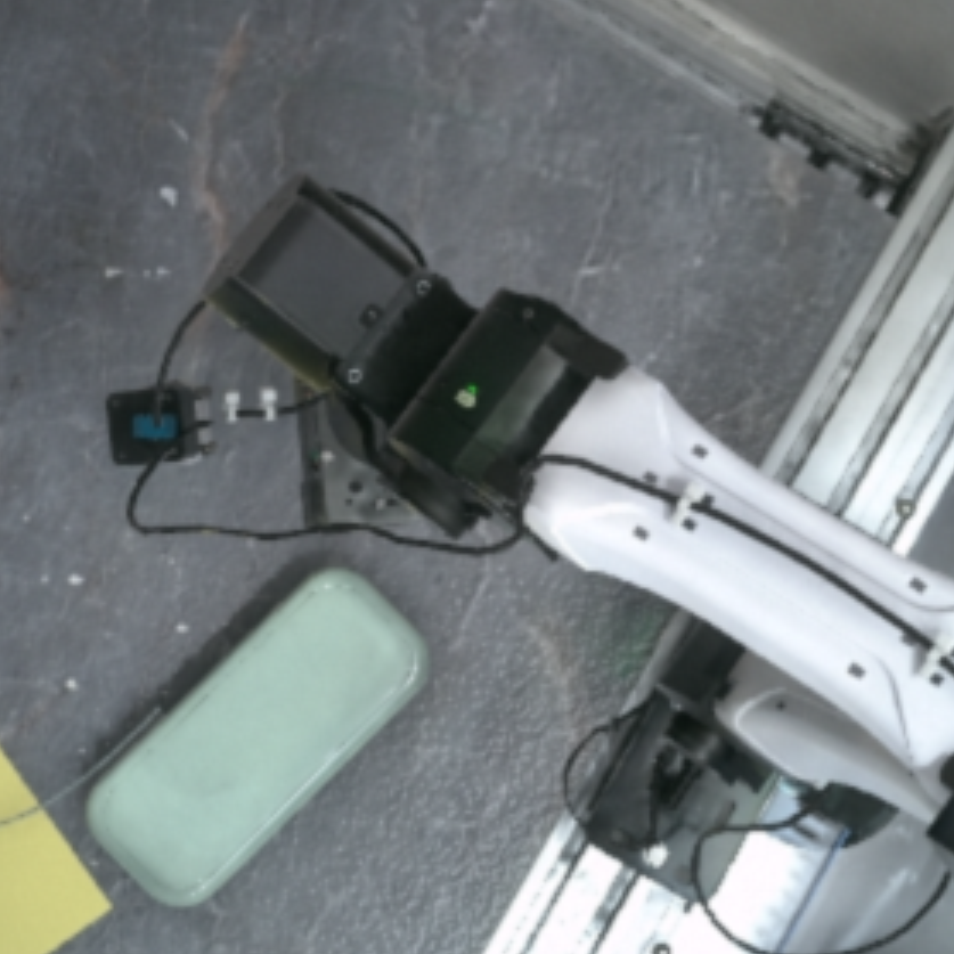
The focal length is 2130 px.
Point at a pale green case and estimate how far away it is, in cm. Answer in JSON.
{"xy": [265, 767], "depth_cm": 101.5}
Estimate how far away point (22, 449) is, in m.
1.04
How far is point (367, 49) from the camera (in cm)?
107.5
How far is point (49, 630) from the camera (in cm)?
103.9
